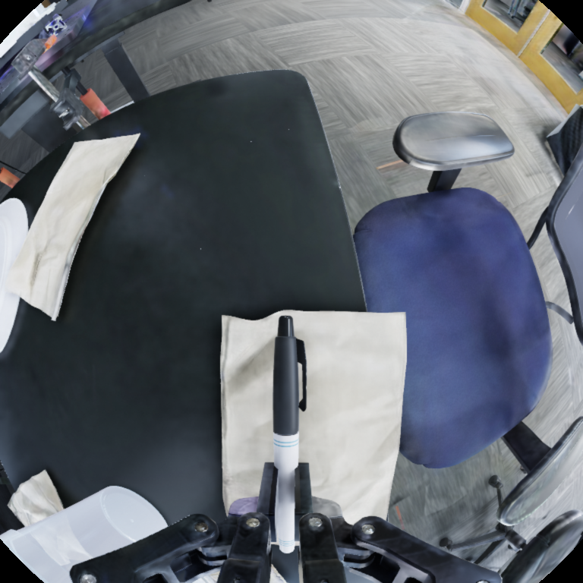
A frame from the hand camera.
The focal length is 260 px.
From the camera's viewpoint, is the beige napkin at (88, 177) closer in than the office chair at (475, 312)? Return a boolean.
True
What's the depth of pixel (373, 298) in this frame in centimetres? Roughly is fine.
~39cm
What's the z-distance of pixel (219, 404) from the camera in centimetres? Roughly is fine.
~14cm
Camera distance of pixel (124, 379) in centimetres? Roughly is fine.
~14cm
